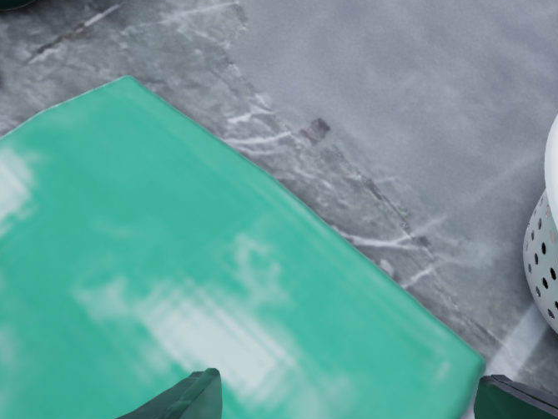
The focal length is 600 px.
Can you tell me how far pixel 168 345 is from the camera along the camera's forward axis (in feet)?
0.84

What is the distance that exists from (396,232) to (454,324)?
0.05m

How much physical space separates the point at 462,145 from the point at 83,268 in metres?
0.21

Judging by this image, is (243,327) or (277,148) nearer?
(243,327)

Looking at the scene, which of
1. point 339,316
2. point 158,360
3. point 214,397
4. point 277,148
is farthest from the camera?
point 277,148

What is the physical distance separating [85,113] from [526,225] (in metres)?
0.24

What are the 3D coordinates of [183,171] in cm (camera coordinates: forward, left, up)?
(28.9, 4.5, 1.8)

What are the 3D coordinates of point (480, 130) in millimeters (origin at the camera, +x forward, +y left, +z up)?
(341, -115, 45)

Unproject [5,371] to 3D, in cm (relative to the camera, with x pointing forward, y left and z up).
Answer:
(24.2, 10.9, -6.5)

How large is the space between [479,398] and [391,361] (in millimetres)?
146

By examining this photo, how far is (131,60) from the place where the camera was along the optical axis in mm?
315

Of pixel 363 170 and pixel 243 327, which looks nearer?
pixel 243 327

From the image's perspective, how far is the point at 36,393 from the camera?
241 millimetres

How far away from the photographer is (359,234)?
30.2 cm

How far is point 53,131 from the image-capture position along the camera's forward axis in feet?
0.93

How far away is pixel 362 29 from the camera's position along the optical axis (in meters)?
0.35

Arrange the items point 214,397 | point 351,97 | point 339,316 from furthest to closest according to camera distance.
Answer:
1. point 351,97
2. point 339,316
3. point 214,397

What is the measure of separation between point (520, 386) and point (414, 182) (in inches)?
8.26

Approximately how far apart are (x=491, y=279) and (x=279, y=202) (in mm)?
117

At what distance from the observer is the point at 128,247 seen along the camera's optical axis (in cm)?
27.0

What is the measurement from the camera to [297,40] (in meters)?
0.34

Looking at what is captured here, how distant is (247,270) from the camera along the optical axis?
0.28 meters

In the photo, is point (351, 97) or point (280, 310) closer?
point (280, 310)
